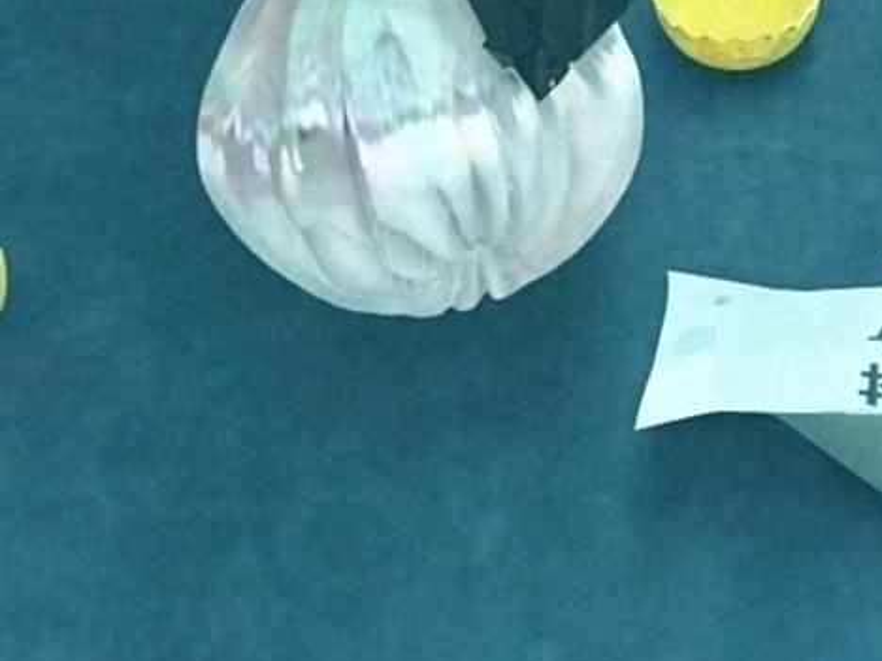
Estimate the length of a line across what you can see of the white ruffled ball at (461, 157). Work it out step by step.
Real size ≈ 10.6 cm
Edge pixels: (224, 45), (602, 224)
Size in pixels = √((602 - 224)² + (224 - 45)²) = 418 px
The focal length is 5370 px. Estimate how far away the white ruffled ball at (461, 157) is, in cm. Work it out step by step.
Distance = focal length × real size / size in pixels = 5370 × 10.6 / 418 = 136.2 cm
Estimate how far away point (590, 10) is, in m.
1.294
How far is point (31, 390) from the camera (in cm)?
141.3
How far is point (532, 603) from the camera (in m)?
1.352
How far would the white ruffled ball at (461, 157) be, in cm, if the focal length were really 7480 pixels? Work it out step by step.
Distance = focal length × real size / size in pixels = 7480 × 10.6 / 418 = 189.7 cm
